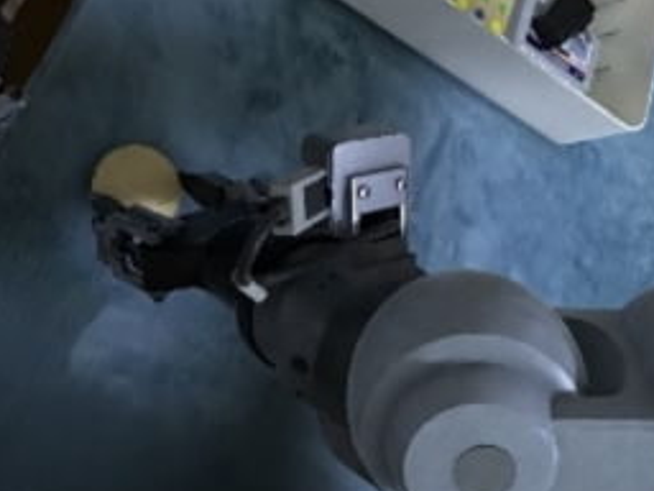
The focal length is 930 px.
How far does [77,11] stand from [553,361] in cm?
40.8

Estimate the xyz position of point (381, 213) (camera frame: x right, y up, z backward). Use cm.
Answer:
(2.4, 1.4, -39.8)

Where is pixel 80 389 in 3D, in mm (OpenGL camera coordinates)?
(-145, -83, -579)

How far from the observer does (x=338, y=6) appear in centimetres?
70.6

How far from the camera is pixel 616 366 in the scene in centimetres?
37.3

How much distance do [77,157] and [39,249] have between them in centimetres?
6.1

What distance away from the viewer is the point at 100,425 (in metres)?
0.583

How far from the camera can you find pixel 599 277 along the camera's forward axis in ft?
2.667

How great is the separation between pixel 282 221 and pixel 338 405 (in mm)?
94

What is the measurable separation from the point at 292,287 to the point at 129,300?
8.62 inches

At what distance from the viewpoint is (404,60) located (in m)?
0.732

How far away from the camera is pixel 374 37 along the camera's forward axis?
72.0 cm

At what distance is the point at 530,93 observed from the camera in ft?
2.392

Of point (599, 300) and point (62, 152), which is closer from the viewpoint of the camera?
point (62, 152)

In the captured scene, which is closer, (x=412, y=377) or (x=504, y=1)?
(x=412, y=377)

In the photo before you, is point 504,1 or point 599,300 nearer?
point 504,1

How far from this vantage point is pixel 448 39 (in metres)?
0.696

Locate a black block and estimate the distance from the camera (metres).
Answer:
[560,21], 0.746 metres
